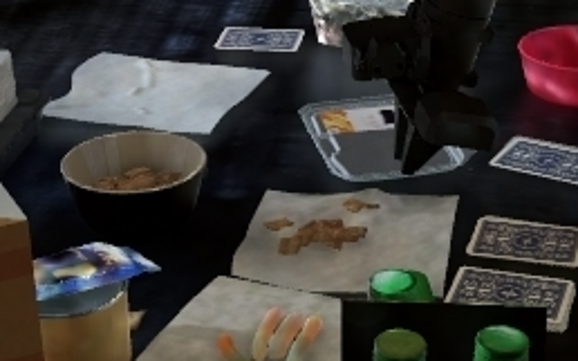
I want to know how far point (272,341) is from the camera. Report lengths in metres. 1.04 meters.
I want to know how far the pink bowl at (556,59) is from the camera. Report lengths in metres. 1.50 meters.
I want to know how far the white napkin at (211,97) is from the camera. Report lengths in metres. 1.46 meters.
